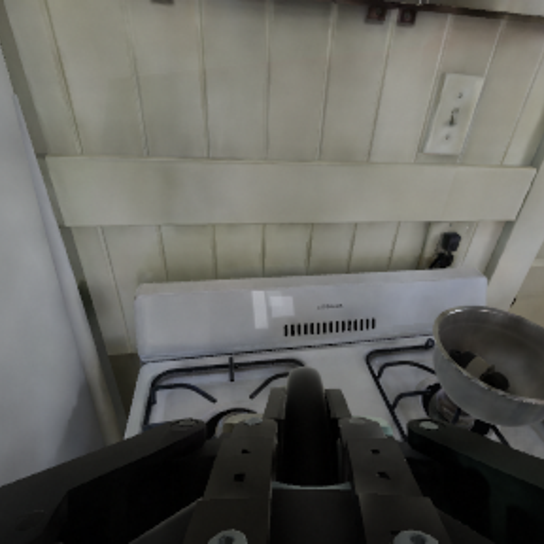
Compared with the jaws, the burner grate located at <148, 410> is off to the left.
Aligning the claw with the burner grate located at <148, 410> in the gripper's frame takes 8.1 inches to the left and 4.5 inches down.
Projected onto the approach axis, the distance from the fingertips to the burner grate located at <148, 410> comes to 13.0 inches.
